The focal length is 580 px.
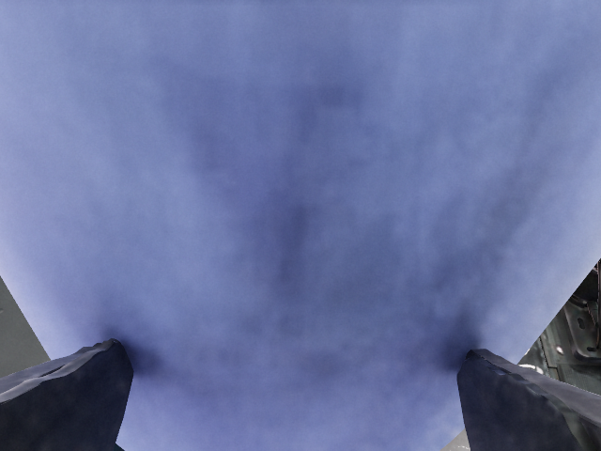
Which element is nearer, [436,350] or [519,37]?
[519,37]

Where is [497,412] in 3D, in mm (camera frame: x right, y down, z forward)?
(37, 36, 109)

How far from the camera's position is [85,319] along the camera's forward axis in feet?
0.427

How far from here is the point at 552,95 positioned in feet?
0.247

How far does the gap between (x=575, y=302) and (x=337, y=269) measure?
652 mm

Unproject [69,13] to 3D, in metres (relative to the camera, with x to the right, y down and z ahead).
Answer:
(-0.027, -0.025, 0.069)

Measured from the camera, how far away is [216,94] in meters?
0.073

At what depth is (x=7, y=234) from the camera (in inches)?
4.74

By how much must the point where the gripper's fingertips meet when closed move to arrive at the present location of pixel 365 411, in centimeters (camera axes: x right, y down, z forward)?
(1.8, 2.1, 1.5)

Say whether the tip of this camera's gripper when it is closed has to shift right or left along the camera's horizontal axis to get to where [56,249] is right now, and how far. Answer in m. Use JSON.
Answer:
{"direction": "left", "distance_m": 0.045}

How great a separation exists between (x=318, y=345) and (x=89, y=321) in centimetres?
5.2

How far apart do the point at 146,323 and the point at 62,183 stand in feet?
0.124

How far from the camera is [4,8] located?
0.072 metres

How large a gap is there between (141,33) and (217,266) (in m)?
0.043

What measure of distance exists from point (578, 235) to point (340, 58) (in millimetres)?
69

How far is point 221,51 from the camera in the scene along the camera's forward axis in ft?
0.223

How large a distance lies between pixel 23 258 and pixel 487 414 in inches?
4.00

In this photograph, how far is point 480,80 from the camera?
0.071m

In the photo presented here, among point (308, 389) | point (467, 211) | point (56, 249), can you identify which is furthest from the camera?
point (308, 389)

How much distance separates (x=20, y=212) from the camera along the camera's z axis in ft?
0.356

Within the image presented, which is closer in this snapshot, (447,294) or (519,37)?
(519,37)

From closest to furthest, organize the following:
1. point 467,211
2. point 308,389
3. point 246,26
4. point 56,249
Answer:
1. point 246,26
2. point 467,211
3. point 56,249
4. point 308,389

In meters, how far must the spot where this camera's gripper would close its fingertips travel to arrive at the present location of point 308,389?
0.013

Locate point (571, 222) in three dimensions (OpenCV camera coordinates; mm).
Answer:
(50, -1, 104)

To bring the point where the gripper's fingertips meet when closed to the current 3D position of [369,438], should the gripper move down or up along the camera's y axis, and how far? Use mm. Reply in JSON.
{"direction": "down", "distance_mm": 34}

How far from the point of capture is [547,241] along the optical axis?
0.106m
